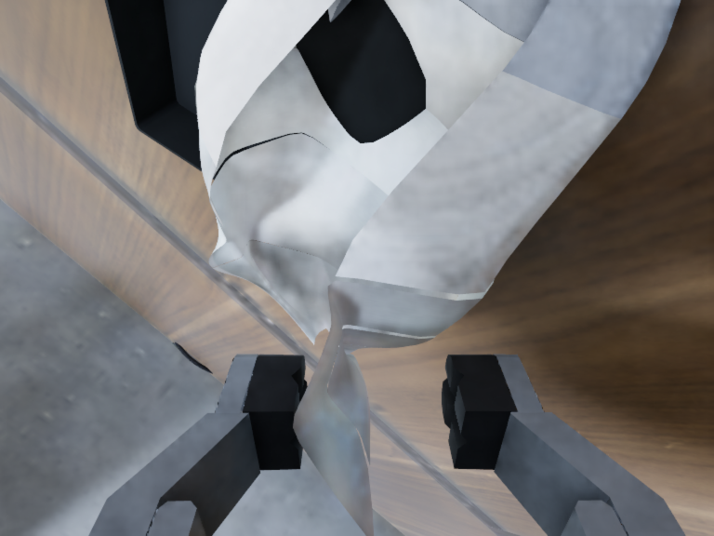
| side offset from the fingertips to point (692,202) | right by 0.07 m |
| side offset from the fingertips to point (669,382) | right by 0.09 m |
| side offset from the fingertips to point (441,337) | right by 0.03 m |
| point (441,337) range from camera | 0.18 m |
